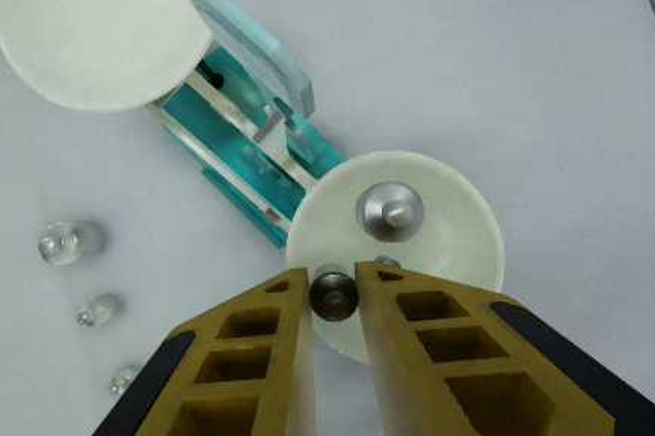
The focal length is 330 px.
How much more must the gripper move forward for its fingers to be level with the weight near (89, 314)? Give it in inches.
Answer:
2.2 in.
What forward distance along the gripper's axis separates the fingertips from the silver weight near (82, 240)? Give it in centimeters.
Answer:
7.7 cm.
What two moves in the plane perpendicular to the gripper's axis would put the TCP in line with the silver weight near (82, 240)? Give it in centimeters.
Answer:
12.6 cm to the left; 4.8 cm down.
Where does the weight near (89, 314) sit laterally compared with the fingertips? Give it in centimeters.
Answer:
12.1 cm to the left.
